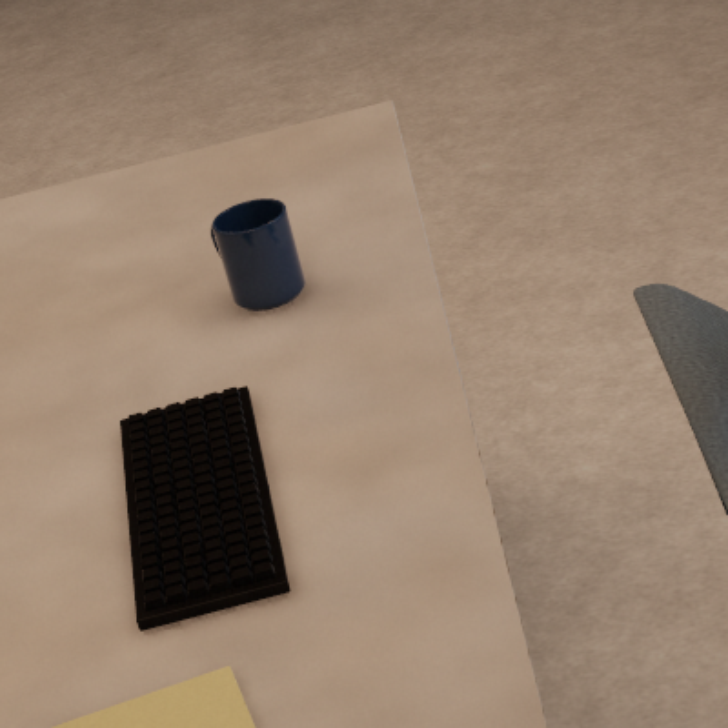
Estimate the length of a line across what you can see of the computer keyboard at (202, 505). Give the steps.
Real size: about 13.1 cm
Edges: (129, 521), (271, 492)
Size in the image = sqrt((271 - 129)^2 + (521 - 492)^2) = 145 px
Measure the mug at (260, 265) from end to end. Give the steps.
Real size: about 12.2 cm
Edges: (243, 202), (272, 309)
Size in the image = sqrt((272 - 243)^2 + (309 - 202)^2) = 111 px
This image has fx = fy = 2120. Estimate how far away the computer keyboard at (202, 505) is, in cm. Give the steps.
Depth = focal length * real size / size in the image = 2120 * 13.1 / 145 = 191.5 cm
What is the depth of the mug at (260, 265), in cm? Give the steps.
Depth = focal length * real size / size in the image = 2120 * 12.2 / 111 = 233.0 cm
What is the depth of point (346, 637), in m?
1.675
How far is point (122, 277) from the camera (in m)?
2.410
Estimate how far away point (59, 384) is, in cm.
221.3
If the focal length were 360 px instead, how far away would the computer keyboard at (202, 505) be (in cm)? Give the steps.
Depth = focal length * real size / size in the image = 360 * 13.1 / 145 = 32.5 cm
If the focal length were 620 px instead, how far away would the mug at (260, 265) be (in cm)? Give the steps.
Depth = focal length * real size / size in the image = 620 * 12.2 / 111 = 68.1 cm
